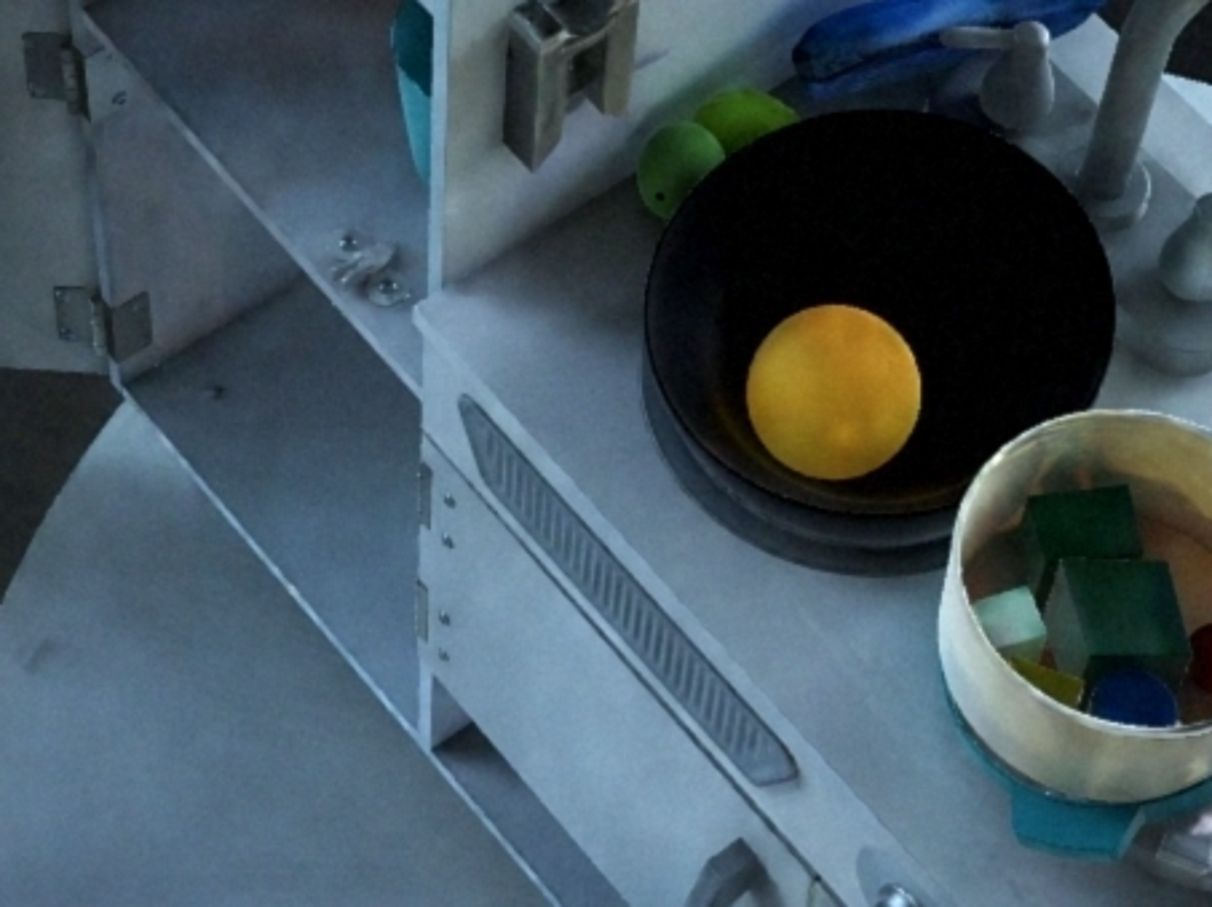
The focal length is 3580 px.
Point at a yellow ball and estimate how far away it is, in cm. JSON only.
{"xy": [812, 365], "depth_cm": 126.8}
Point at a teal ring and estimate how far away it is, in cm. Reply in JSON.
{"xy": [1060, 825], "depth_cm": 119.3}
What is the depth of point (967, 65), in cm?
138.8
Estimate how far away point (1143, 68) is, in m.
1.281
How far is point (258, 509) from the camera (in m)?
1.690
